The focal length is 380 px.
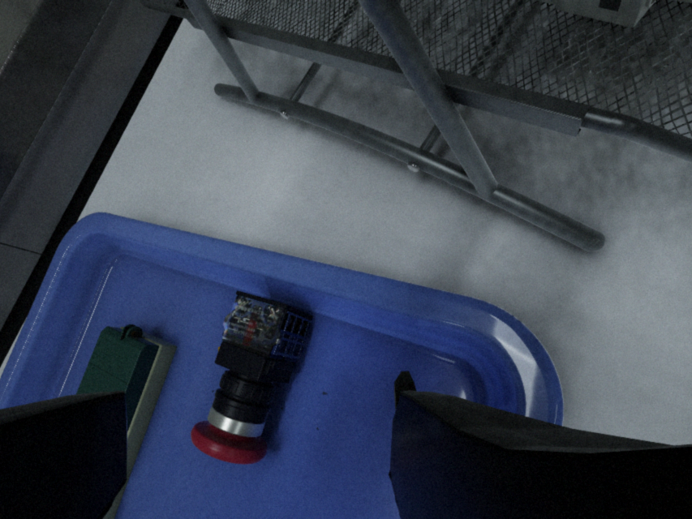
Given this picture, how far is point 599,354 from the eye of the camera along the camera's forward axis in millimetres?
166

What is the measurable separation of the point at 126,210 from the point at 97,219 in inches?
1.85

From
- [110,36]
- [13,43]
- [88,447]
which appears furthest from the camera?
[110,36]

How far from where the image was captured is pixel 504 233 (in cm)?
19.3

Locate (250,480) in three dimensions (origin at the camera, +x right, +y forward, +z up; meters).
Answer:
(-0.052, 0.199, -0.119)

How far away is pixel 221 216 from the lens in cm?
26.4

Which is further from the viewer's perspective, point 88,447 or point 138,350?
point 138,350

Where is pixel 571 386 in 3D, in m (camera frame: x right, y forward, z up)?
(0.095, 0.166, -0.054)

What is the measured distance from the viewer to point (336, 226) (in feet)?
0.748

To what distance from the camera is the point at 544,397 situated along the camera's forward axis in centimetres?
13.8

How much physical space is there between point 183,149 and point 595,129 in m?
0.280

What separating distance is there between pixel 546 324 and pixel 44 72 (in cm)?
37.1

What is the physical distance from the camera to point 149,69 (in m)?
0.367

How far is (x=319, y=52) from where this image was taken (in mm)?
164

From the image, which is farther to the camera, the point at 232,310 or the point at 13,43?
the point at 13,43

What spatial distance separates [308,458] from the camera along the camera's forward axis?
19.2 cm

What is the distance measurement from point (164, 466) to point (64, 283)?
0.153 m
